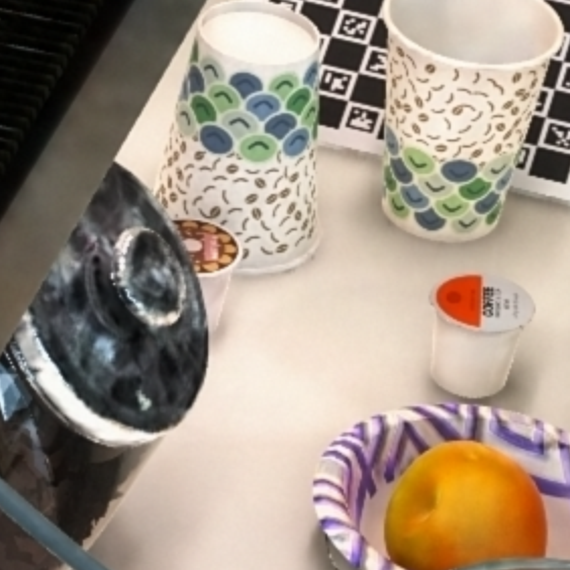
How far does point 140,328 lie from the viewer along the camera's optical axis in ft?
6.24

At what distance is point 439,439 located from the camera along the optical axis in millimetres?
2067

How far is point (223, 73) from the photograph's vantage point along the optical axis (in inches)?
84.97

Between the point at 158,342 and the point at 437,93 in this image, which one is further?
the point at 437,93

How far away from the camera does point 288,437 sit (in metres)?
2.10

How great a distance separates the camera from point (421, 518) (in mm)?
1982

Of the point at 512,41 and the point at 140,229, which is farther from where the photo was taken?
the point at 512,41

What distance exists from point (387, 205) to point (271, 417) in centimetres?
19.1

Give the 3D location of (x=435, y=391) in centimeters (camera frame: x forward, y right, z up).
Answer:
(214.3, 7.1, -5.0)

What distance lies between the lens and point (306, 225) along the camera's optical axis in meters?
2.21

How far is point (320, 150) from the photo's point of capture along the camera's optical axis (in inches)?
90.80

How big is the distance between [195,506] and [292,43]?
26.0cm

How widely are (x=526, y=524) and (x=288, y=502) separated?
0.13 meters

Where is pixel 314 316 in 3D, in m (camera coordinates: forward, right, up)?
(2.182, 0.014, -0.015)

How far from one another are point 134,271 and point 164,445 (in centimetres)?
21.6

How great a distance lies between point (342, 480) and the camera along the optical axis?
6.622 ft

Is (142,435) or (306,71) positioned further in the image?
(306,71)
